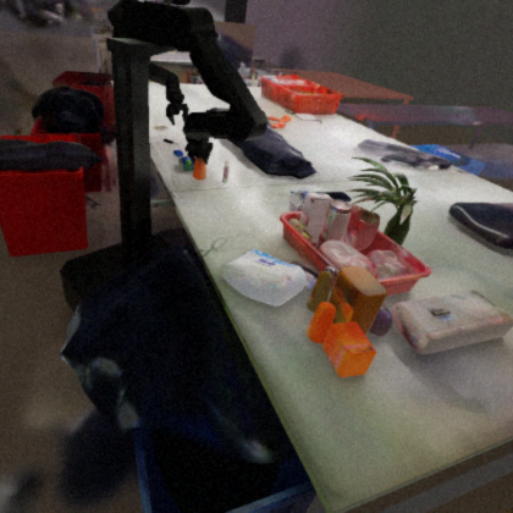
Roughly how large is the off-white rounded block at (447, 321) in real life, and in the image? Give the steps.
True size ≈ 28.9 cm
Opposite edges: (397, 330), (505, 312)
Size in pixels = sqrt((505 - 397)^2 + (330 - 312)^2) = 109 px
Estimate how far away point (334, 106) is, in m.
2.896
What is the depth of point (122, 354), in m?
0.938
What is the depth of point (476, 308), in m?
0.897
